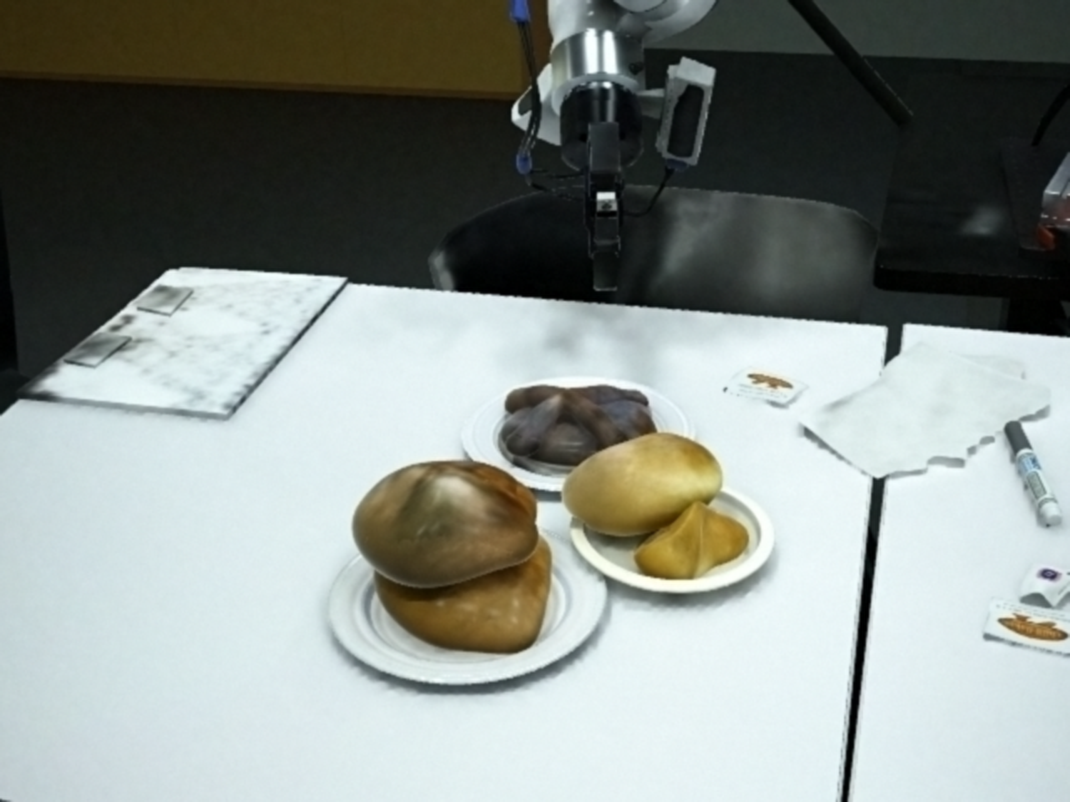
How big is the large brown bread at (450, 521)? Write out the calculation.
Actual size ≈ 12.3 cm
Endpoints: (352, 534), (536, 511)
Size in the image = √((536 - 352)² + (534 - 511)²) = 185 px
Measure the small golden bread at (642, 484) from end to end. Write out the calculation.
Actual size ≈ 11.3 cm
Endpoints: (566, 510), (716, 460)
Size in the image = √((716 - 566)² + (510 - 460)²) = 158 px
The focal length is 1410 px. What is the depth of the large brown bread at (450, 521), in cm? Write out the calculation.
Distance = focal length · actual size / size in the image = 1410 · 12.3 / 185 = 93.7 cm
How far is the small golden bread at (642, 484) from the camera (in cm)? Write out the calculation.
Distance = focal length · actual size / size in the image = 1410 · 11.3 / 158 = 100.8 cm
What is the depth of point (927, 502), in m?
1.064
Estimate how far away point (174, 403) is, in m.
1.225
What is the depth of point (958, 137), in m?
1.782
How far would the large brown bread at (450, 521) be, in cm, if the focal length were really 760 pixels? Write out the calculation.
Distance = focal length · actual size / size in the image = 760 · 12.3 / 185 = 50.5 cm
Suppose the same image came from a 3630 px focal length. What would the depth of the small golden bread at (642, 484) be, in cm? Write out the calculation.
Distance = focal length · actual size / size in the image = 3630 · 11.3 / 158 = 259.6 cm
